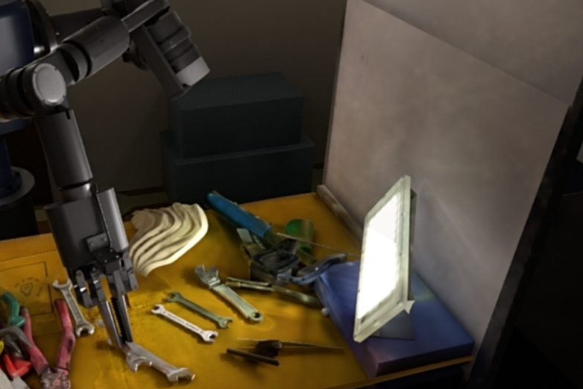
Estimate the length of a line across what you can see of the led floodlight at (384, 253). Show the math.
Physical size ~ 21.5 cm
Edge pixels: (384, 338), (385, 194)
Size in the image = sqrt((385 - 384)**2 + (338 - 194)**2) = 144 px
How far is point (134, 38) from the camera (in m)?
0.953
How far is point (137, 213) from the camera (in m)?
1.123
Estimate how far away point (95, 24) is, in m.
0.859
